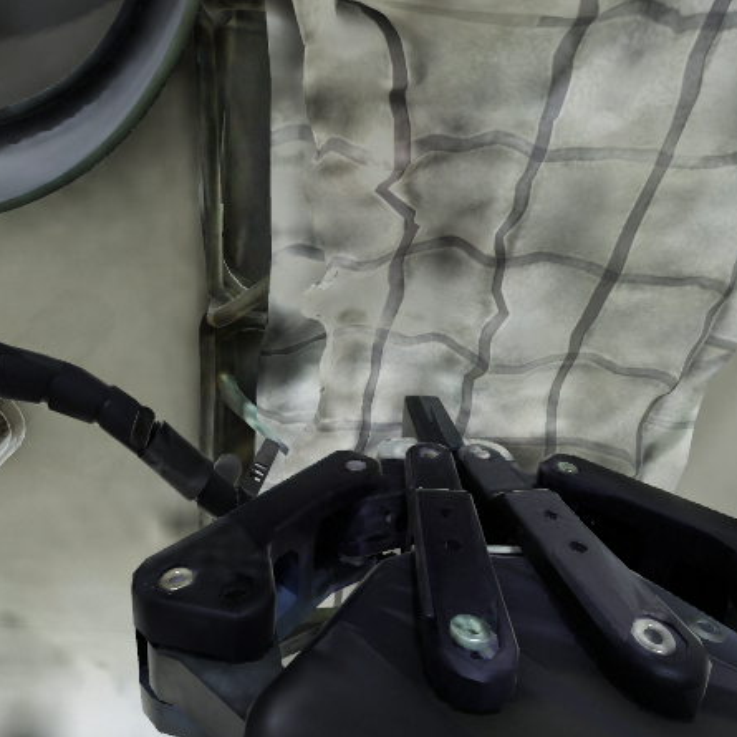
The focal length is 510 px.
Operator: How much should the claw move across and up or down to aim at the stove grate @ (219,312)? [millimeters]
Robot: 69 millimeters left, 31 millimeters up
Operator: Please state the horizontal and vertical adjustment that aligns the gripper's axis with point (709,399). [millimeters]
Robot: 160 millimeters right, 25 millimeters down
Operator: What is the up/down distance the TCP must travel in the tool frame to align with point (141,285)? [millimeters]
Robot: 36 millimeters up
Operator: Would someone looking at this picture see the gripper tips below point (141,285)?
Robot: yes
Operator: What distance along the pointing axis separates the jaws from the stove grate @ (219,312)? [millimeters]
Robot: ~30 millimeters
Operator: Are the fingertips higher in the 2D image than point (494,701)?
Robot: yes
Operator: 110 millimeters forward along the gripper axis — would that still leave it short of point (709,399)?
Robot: no
